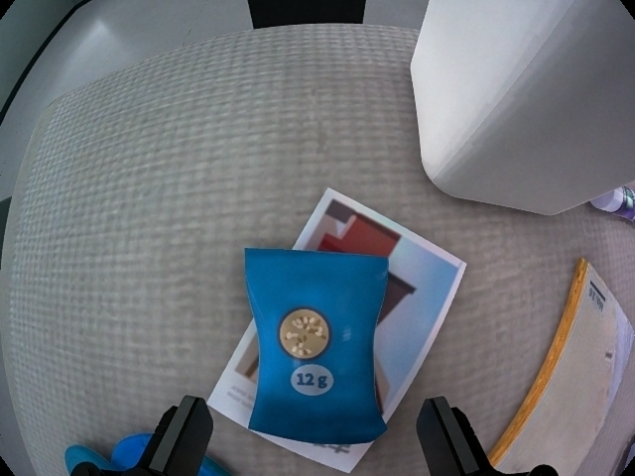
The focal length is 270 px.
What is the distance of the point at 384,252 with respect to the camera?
141 mm

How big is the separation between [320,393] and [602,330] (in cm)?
24.0

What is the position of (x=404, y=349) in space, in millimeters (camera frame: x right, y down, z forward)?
(47, 60, 129)

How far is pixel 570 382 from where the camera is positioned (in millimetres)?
113

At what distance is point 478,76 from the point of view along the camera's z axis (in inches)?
2.90

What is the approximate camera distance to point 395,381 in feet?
0.409

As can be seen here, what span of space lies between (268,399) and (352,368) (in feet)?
0.139

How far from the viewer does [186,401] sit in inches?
3.02

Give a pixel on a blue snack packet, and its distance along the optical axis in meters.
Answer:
(307, 375), 0.101 meters

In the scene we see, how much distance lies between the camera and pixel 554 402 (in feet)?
0.362

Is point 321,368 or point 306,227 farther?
point 306,227

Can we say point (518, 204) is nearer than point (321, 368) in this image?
No

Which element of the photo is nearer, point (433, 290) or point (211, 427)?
point (211, 427)

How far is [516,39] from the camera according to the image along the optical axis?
1.89 inches

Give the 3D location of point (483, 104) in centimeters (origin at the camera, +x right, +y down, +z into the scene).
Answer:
(6.3, -5.1, 7.8)

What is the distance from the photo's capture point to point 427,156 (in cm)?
13.8

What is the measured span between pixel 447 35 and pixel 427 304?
0.143 m

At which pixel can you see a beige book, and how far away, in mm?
(550, 427), 105 mm

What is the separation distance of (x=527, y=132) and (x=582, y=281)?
157mm
